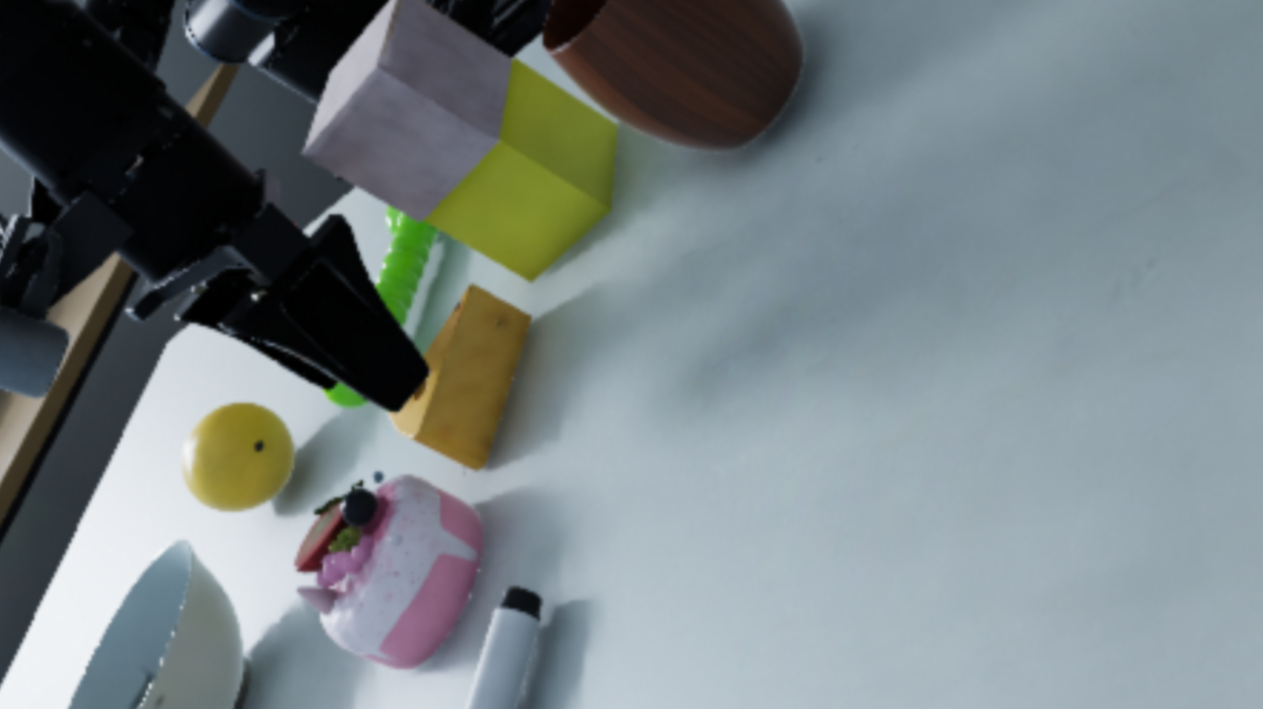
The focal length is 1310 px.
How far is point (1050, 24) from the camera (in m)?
0.378
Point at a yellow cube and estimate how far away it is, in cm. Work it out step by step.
Pixel: (558, 150)
Endpoints: (489, 259), (580, 100)
Apparent size = sqrt((580 - 489)^2 + (259 - 100)^2) = 183 px
Real size: about 8.3 cm
Distance from the camera = focal length * real size / apparent size = 1310 * 8.3 / 183 = 59.4 cm
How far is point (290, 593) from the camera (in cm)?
64.0
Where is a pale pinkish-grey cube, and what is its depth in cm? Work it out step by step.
Pixel: (441, 75)
Endpoints: (361, 188), (465, 29)
Apparent size = sqrt((465 - 361)^2 + (188 - 29)^2) = 190 px
Real size: about 8.2 cm
Distance from the camera = focal length * real size / apparent size = 1310 * 8.2 / 190 = 56.5 cm
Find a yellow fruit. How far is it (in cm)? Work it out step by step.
Pixel: (250, 444)
Endpoints: (182, 457), (294, 457)
Apparent size = 294 - 182 = 112 px
Real size: about 5.8 cm
Distance from the camera = focal length * real size / apparent size = 1310 * 5.8 / 112 = 67.8 cm
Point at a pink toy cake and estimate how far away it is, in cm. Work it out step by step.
Pixel: (424, 538)
Endpoints: (345, 648), (428, 481)
Apparent size = sqrt((428 - 345)^2 + (648 - 481)^2) = 186 px
Real size: about 6.6 cm
Distance from the camera = focal length * real size / apparent size = 1310 * 6.6 / 186 = 46.5 cm
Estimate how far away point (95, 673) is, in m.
0.656
